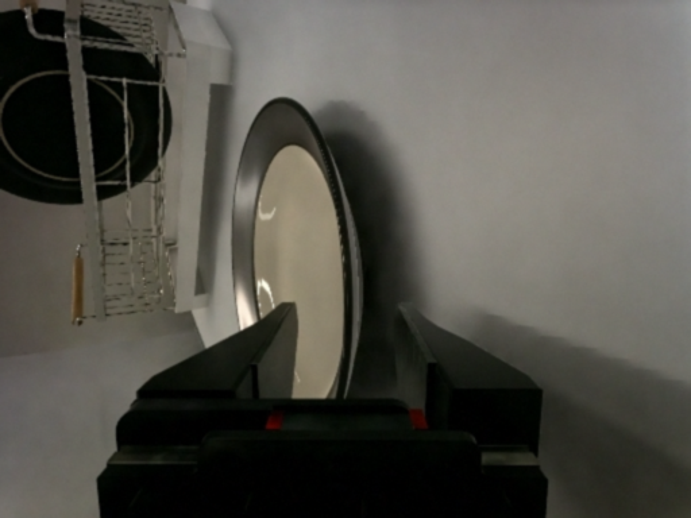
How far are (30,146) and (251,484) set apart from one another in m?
0.54

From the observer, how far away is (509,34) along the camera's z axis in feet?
0.50

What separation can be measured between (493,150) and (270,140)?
19.0 cm

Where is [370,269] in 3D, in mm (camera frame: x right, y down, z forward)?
(14, 6, 247)

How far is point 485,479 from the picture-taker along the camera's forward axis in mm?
80

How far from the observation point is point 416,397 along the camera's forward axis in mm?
127

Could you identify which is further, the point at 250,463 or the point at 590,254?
the point at 590,254

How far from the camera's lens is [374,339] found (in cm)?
24.7

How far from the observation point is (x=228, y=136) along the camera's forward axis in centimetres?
54.0

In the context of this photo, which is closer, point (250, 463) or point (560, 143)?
point (250, 463)

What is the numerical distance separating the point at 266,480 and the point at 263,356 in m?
0.04

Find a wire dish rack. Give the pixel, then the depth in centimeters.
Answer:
(76, 80), 45.0 centimeters

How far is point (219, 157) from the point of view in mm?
596

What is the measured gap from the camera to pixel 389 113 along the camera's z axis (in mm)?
222

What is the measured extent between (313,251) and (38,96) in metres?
0.37

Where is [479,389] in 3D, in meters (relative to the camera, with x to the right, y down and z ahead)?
(0.029, 0.028, 0.099)

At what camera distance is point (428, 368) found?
0.11 meters

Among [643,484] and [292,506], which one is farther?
[643,484]
